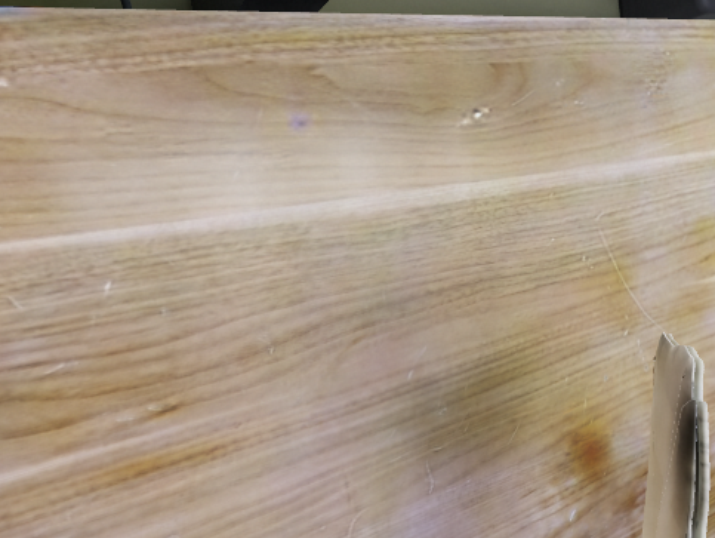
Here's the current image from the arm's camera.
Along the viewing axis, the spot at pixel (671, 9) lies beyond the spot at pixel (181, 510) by 1.226 m.
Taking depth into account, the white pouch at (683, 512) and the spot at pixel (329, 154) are 0.244 m apart.
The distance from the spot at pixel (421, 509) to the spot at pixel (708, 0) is 1.611 m.
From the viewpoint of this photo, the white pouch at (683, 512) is 0.219 m away.
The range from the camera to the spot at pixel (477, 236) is 0.382 m.
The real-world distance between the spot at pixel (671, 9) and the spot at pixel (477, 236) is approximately 1.517 m.
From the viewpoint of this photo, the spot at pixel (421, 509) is 0.365 m away.
